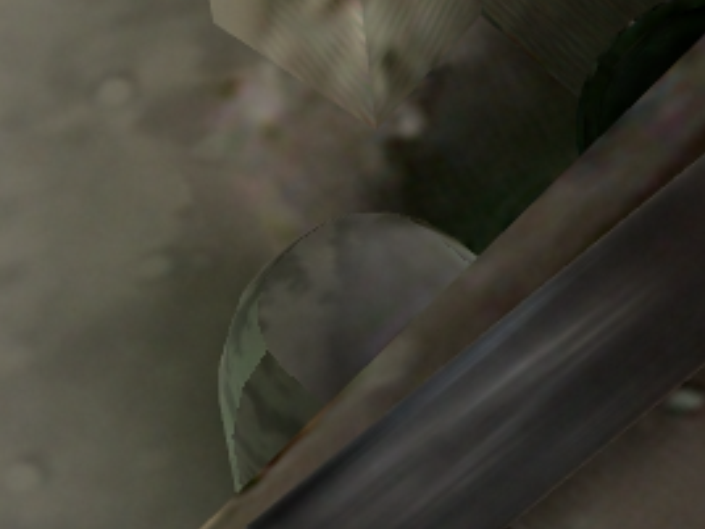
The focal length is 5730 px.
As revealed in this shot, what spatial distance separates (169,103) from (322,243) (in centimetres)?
30.0

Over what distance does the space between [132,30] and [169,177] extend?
0.193 feet

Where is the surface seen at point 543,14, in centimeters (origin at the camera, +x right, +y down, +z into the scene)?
(6.1, -8.0, 184.5)

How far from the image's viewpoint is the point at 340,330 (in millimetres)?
1574

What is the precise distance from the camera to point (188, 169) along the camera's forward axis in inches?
73.61

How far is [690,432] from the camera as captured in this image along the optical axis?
0.971 metres

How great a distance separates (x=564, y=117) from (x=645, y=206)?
905mm

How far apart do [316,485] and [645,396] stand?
5.8 cm

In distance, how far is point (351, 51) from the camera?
1.836 m

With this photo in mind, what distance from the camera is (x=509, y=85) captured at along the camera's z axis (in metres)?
1.874

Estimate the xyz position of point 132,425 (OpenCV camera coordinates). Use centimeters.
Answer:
(-7.0, 5.1, 182.5)

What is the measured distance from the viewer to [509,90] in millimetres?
1873

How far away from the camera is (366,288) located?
158.0cm

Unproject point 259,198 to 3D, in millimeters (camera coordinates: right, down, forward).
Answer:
(-30, -21, 1862)

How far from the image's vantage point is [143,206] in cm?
186.5

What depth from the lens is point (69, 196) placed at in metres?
1.869
